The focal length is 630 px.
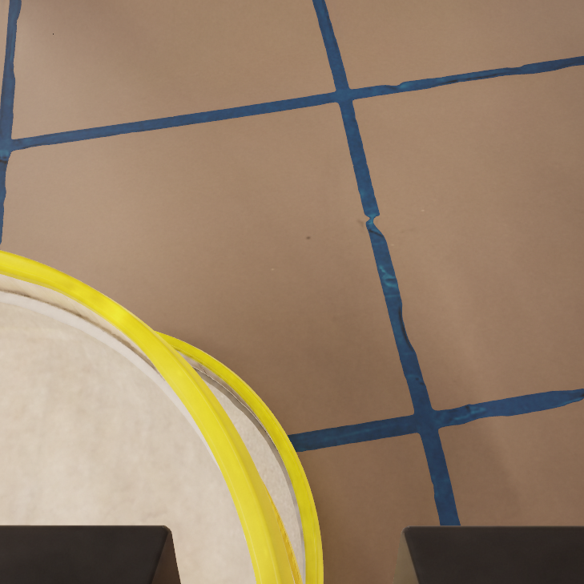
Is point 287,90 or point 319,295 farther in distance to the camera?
point 287,90

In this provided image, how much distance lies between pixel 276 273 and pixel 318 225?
0.043 metres

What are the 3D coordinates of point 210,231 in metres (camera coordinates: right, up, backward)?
(-0.052, 0.038, -0.402)

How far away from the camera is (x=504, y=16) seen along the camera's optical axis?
0.476 meters

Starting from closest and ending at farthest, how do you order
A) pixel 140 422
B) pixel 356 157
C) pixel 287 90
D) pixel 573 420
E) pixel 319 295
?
1. pixel 140 422
2. pixel 573 420
3. pixel 319 295
4. pixel 356 157
5. pixel 287 90

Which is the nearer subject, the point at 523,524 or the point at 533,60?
the point at 523,524

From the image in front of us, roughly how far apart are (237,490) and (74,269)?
0.295 m

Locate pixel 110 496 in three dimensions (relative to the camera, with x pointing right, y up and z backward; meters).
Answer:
(-0.050, -0.056, -0.172)

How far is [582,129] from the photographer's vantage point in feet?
1.392

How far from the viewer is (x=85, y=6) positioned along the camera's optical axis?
0.504 m

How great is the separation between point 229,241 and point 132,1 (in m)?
0.245

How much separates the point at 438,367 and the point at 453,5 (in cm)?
29.8

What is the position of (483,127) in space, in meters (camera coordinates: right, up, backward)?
(0.131, 0.113, -0.429)

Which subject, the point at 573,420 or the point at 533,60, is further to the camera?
the point at 533,60

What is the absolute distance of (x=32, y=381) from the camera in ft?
0.610

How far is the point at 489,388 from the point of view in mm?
347

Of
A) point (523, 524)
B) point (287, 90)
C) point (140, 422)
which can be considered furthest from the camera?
point (287, 90)

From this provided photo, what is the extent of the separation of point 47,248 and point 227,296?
123mm

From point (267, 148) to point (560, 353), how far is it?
227 millimetres

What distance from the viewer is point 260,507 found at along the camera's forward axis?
132 mm

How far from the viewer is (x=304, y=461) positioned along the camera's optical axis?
0.334m

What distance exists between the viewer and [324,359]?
359mm

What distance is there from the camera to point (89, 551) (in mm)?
45
